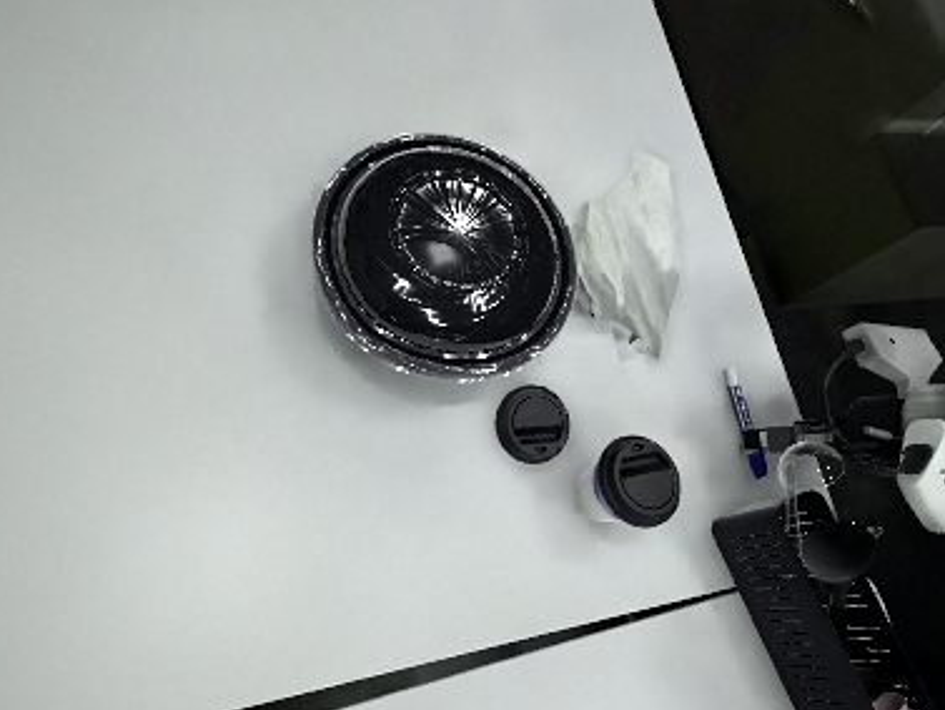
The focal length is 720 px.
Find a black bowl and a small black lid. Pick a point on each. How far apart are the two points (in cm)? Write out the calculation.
Black bowl: pixel (439, 206), depth ≈ 67.2 cm
Small black lid: pixel (527, 427), depth ≈ 71.7 cm
Offset across the image ≈ 23.2 cm
Depth offset = 71.7 − 67.2 = 4.5 cm
Distance = √(offset across the image² + depth offset²) = √(23.2² + 4.5²) = 23.6 cm
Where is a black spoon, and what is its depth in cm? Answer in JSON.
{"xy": [823, 555], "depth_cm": 57.4}
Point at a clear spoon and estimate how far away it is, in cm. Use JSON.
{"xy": [808, 462], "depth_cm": 60.0}
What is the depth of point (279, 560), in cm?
61.6
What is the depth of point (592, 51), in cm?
100.8
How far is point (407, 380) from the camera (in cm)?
72.0
